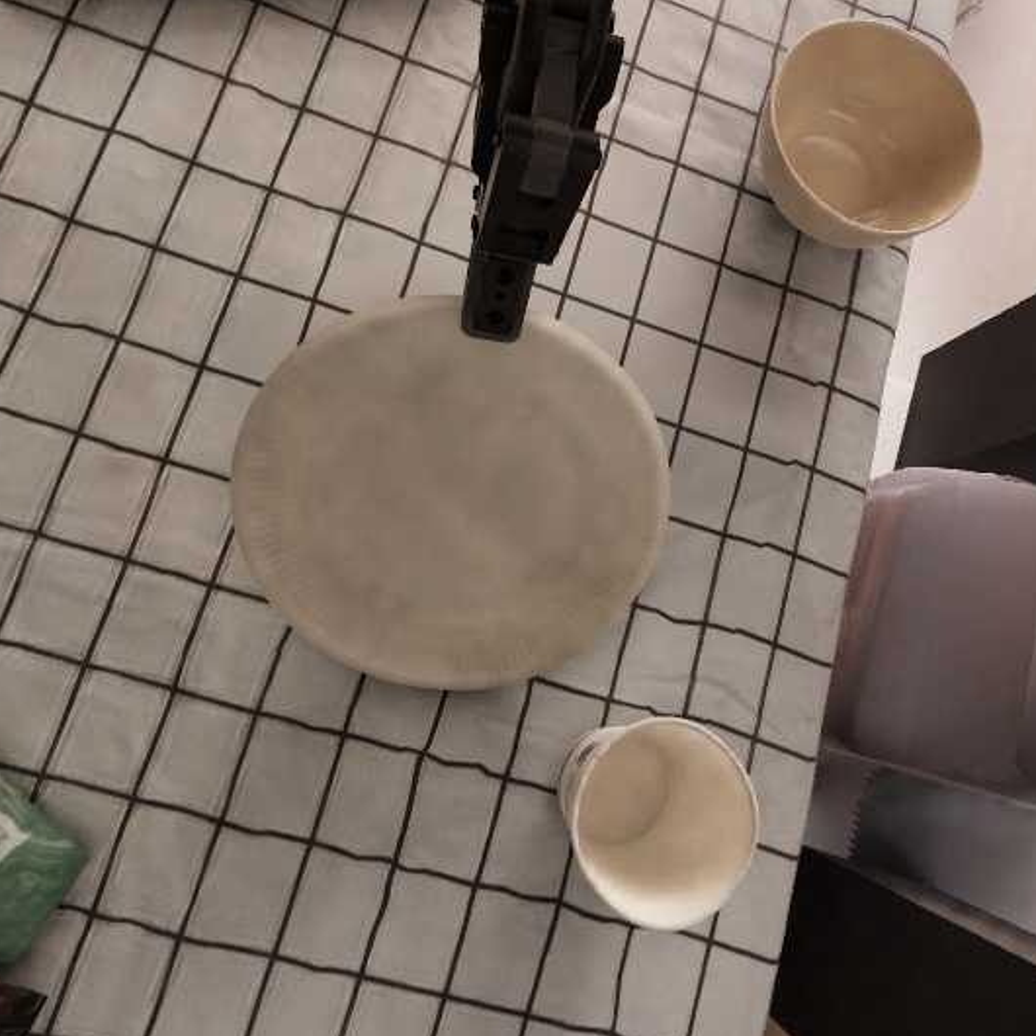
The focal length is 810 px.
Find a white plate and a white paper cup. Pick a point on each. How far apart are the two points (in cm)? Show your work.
White plate: at (511, 561), depth ≈ 35.9 cm
White paper cup: at (630, 784), depth ≈ 38.1 cm
Gap across the image ≈ 11.9 cm
Depth gap = 38.1 - 35.9 = 2.2 cm
Total distance = sqrt(gap across the image^2 + depth gap^2) = sqrt(11.9^2 + 2.2^2) = 12.1 cm
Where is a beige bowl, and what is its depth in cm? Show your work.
Location: (857, 124)
Edge pixels: (870, 20), (870, 247)
Size in pixels = 247 - 20 = 227 px
Real size ≈ 11.8 cm
Depth = focal length * real size / size in pixels = 810 * 11.8 / 227 = 42.1 cm
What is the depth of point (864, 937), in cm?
61.1
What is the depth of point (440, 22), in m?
0.428
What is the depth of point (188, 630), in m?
0.358
